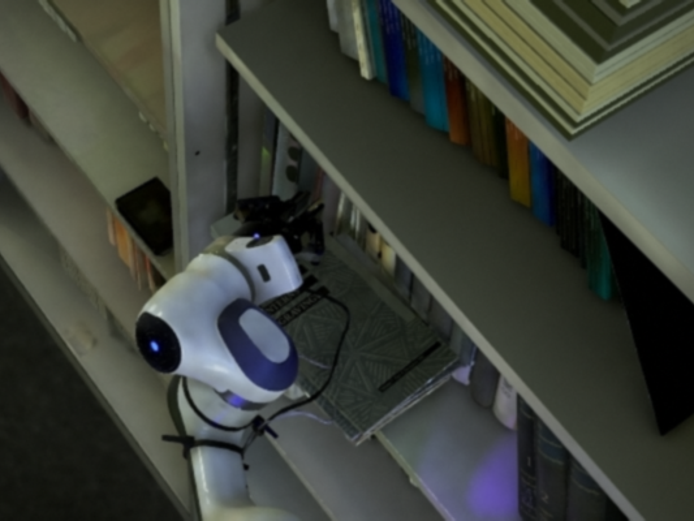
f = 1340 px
Camera-wise, the spot at pixel [47, 354] or the spot at pixel [370, 145], which is closer? The spot at pixel [370, 145]
In terms of depth, which comes first from the camera: the spot at pixel [236, 430] or the spot at pixel [95, 330]? The spot at pixel [236, 430]
Please tell me the depth of the spot at pixel [162, 418] as seen from the camera. About 290 cm
Is the spot at pixel [250, 491] located more distant from the camera compared to the spot at pixel [198, 377]? True or false? True
